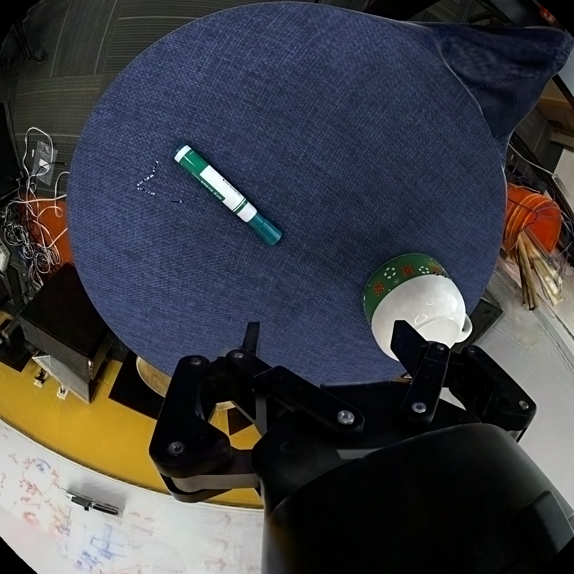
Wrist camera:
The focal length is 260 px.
Give me the direct distance from the spot at x=451, y=317 to the slat at pixel x=522, y=255.
802 mm.
Out of the slat at pixel x=522, y=255 and the marker at pixel x=211, y=177, which one is the farther away?
The slat.
Let me know the depth of the spot at x=376, y=369.
422 mm.
For this photo, is the spot at x=451, y=317 or the spot at x=17, y=200 closer to the camera?
The spot at x=451, y=317.
Less than 400 mm between the lens and the spot at x=195, y=181? (yes/no)
Yes.
i need the depth for the spot at x=226, y=556
761 mm.
